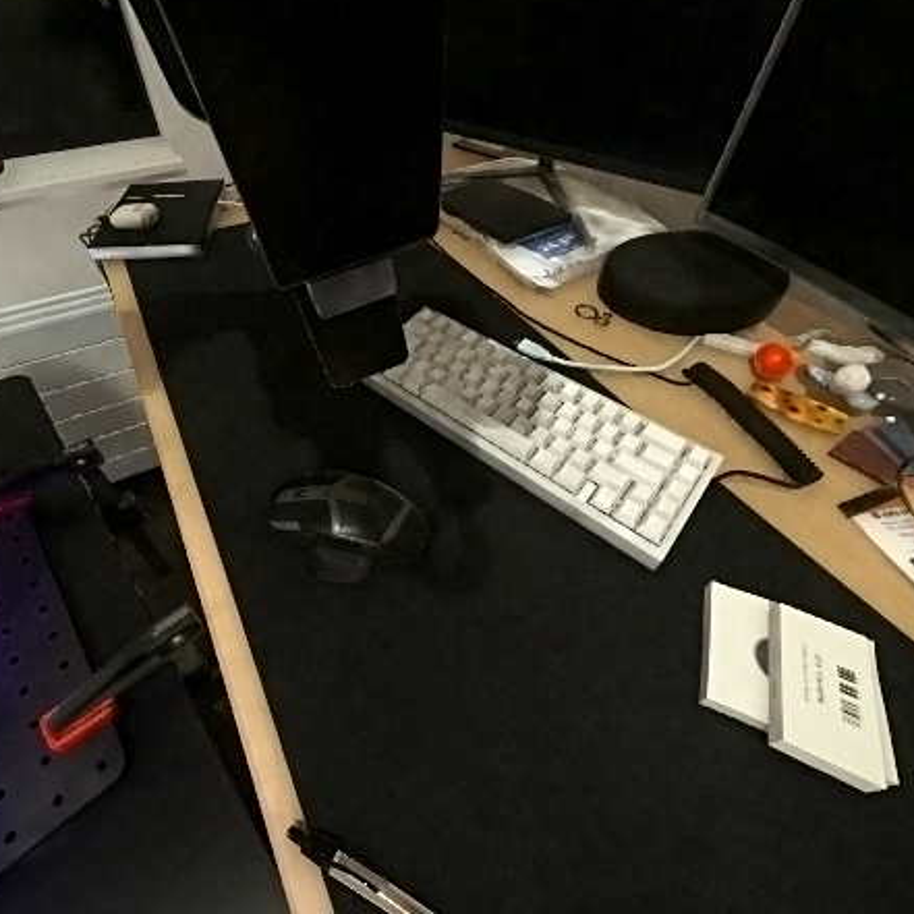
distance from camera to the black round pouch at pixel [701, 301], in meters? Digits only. 0.536
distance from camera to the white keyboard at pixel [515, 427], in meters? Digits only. 0.431
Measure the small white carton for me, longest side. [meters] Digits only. 0.087
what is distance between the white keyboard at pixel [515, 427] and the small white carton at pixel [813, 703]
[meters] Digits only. 0.256
